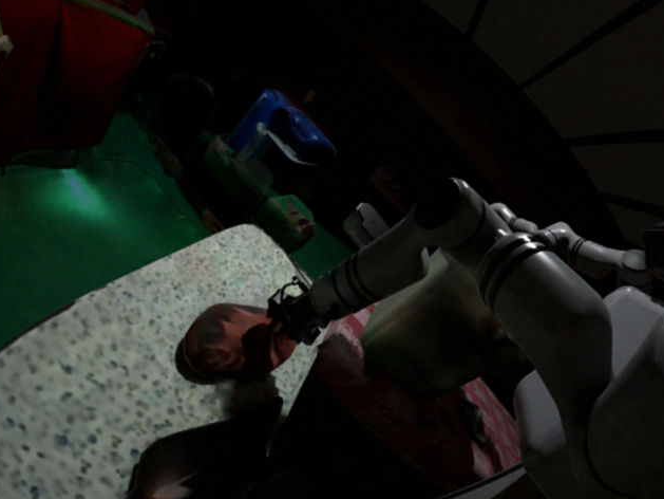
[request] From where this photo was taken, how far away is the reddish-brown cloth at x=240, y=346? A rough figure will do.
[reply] 16 inches.
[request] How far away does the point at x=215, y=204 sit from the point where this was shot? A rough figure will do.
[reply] 71 inches.
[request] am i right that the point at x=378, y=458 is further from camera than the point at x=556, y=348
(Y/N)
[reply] Y.
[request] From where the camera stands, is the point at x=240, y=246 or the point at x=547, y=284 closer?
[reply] The point at x=547, y=284.
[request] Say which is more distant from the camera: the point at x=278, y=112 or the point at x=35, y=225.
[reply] The point at x=278, y=112.
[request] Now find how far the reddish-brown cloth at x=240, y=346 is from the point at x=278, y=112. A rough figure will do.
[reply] 52 inches.
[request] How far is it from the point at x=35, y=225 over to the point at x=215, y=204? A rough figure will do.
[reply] 43 inches.
